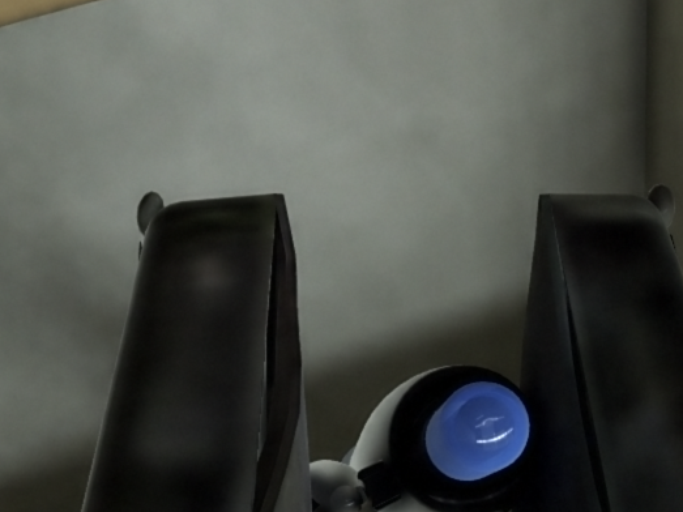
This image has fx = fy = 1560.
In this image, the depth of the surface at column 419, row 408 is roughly 8.2 cm.
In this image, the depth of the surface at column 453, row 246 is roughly 22.5 cm.
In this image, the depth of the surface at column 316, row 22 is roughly 19.7 cm.
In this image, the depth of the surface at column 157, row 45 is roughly 19.1 cm.
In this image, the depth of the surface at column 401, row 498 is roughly 8.4 cm.
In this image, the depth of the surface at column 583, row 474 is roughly 6.7 cm.
